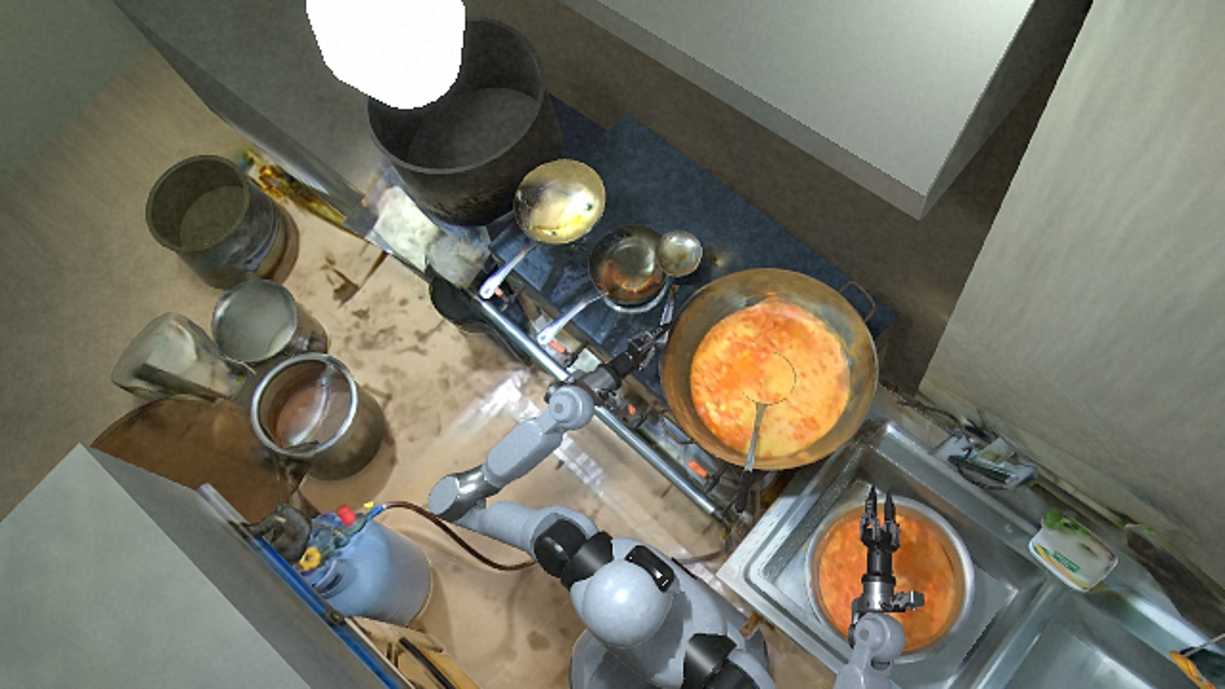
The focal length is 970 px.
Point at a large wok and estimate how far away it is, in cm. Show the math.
Pixel: (705, 370)
Edges: (658, 369), (878, 369)
Span in pixels = 878 - 658 = 220 px
Actual span: about 50.9 cm
Depth = focal length * actual span / span in pixels = 970 * 50.9 / 220 = 224.4 cm
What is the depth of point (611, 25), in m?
1.591
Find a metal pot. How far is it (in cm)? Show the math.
Pixel: (249, 244)
Edges: (182, 261), (253, 183)
Span in pixels = sqrt((253 - 182)^2 + (261 - 183)^2) = 105 px
Actual span: about 37.9 cm
Depth = focal length * actual span / span in pixels = 970 * 37.9 / 105 = 350.1 cm
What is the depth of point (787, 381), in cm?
233.8
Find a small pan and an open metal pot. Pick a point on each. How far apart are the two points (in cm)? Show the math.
Small pan: at (680, 255), depth: about 231.6 cm
Open metal pot: at (314, 429), depth: about 326.2 cm
Offset in the image plane: about 125.9 cm
Depth offset = 326.2 - 231.6 = 94.6 cm
Total distance = sqrt(offset in the image plane^2 + depth offset^2) = sqrt(125.9^2 + 94.6^2) = 157.5 cm
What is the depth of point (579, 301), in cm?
257.9
